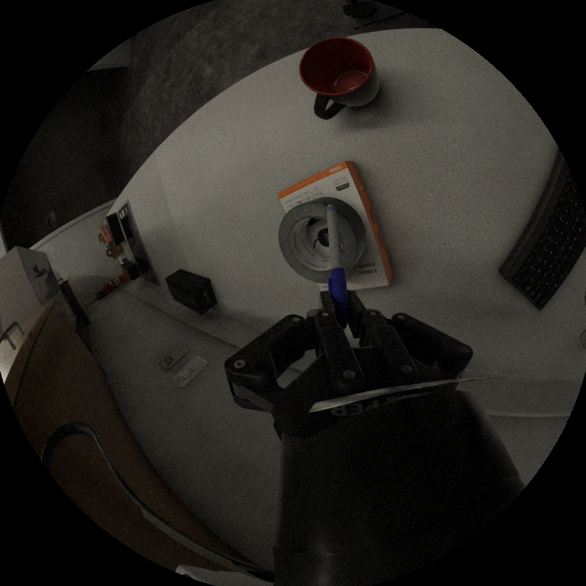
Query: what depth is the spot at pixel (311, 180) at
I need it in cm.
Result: That's 27.1cm.
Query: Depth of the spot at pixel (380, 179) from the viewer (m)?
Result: About 0.256m from the camera.
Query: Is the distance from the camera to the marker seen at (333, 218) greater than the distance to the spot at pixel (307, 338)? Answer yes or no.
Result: yes
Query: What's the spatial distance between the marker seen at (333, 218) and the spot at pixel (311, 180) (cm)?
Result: Somewhere around 11.6cm.
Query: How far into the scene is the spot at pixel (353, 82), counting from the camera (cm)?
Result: The depth is 17.6cm.
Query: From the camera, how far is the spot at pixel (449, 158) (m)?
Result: Its depth is about 0.183m.
